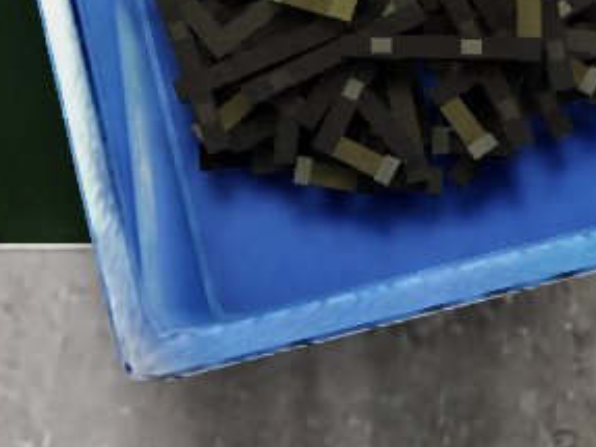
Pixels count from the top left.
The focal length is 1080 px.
Of the point at x=94, y=48 and the point at x=179, y=246, which has the smaller depth?
the point at x=94, y=48
So is the point at x=204, y=38 further from the camera than 5.2 inches, would you say?
yes
Estimate the camera's range to the point at x=565, y=416. No need to be exact.
roughly 9 inches
How long would a straight line from the point at x=570, y=215 to the point at x=94, y=48 be? No need to be exact.
roughly 4 inches
Estimate the camera's range to the point at x=198, y=208. No need to be exact.
roughly 9 inches
Length of the straight line joining the point at x=565, y=416 and the point at x=204, y=38? No need to be exact.
roughly 4 inches
What's the depth to the point at x=570, y=215? No need to be exact.
roughly 9 inches
